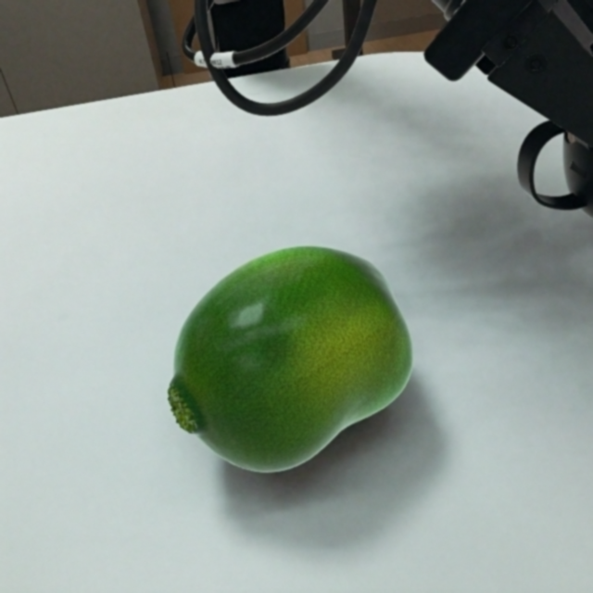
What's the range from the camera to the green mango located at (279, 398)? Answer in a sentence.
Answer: The depth is 17.1 centimetres.
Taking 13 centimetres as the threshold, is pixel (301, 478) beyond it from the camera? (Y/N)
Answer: Y
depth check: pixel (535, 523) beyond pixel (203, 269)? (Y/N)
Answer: N
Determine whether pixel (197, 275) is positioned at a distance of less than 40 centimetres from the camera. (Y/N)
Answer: Y
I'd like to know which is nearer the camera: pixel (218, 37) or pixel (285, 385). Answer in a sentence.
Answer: Pixel (285, 385) sits closer.
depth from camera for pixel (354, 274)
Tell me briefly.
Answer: About 19.4 centimetres.
